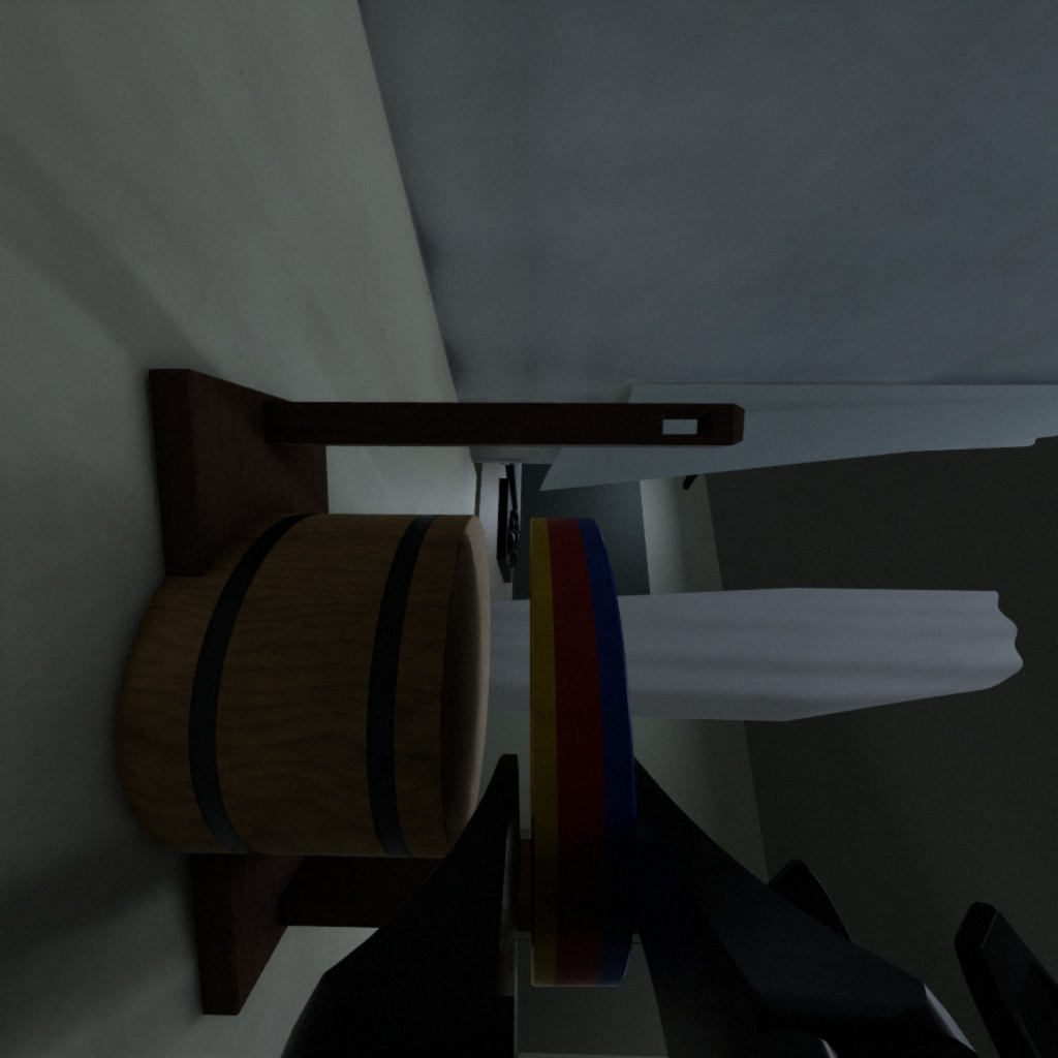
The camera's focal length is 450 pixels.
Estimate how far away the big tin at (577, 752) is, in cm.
8.7
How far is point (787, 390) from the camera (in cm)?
63.9
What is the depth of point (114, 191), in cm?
13.0
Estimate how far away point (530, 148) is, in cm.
37.5
